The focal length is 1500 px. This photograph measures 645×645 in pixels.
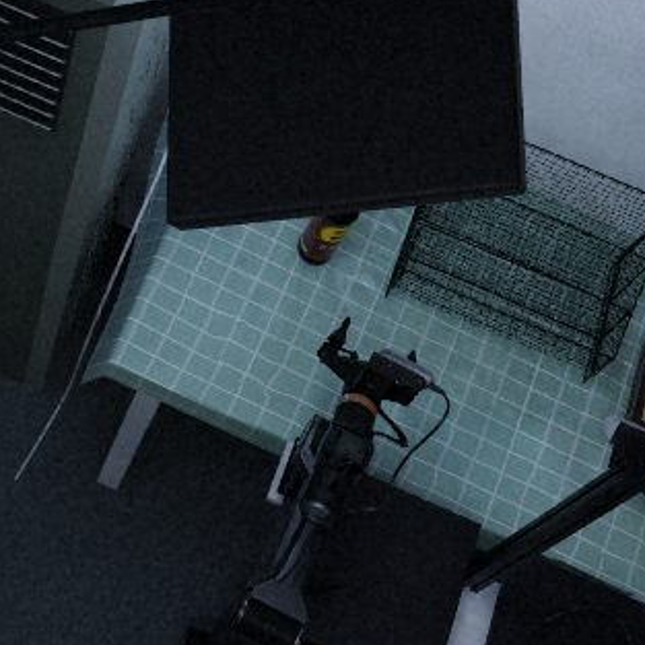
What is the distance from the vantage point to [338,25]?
138.6 cm

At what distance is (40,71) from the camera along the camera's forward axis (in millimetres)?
1977

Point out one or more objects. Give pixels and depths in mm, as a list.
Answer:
- black wire container (600, 322): 2501 mm

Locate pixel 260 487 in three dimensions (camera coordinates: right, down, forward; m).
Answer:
(-0.128, 0.334, 3.084)

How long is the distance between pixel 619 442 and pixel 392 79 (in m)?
0.663

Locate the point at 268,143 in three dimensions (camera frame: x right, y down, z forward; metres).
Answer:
(-0.050, -0.167, 1.391)

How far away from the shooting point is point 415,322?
8.079 feet

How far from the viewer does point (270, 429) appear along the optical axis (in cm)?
232.8

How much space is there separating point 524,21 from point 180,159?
38.48 inches

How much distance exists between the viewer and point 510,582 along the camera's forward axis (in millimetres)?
2302

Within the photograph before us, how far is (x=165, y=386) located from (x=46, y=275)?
37.0 cm

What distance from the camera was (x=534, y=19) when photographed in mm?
2235

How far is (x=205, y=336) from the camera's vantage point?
2.356 m

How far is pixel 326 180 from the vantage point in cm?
136.3
